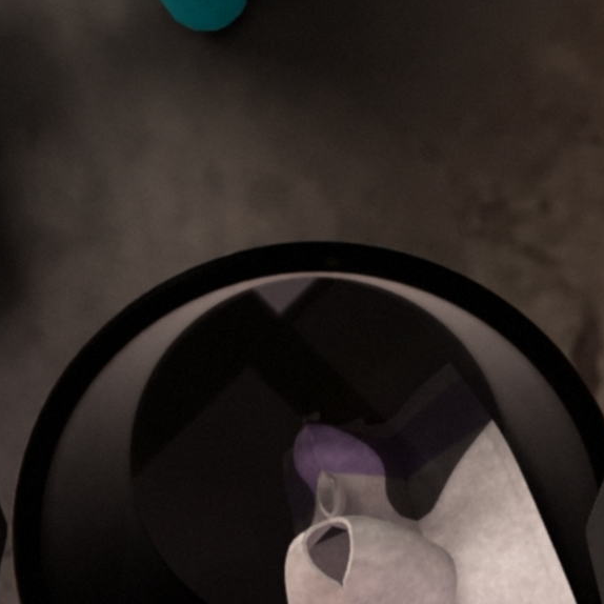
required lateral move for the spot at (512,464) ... right
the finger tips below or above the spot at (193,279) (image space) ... below
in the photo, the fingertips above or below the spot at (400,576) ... above
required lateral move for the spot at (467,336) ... right
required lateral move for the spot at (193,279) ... left
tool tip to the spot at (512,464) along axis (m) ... 0.15
